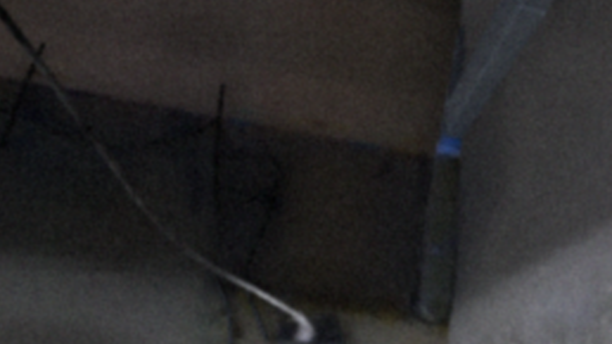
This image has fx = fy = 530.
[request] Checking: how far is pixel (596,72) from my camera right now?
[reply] It's roughly 52.1 cm from the lens.
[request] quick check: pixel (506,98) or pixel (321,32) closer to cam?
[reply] Pixel (506,98) sits closer.
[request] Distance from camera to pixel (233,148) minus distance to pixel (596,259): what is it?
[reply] 54.4 cm, approximately.
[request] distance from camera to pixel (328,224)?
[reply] 94.8 cm, roughly.
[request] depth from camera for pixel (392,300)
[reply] Roughly 89.2 cm.
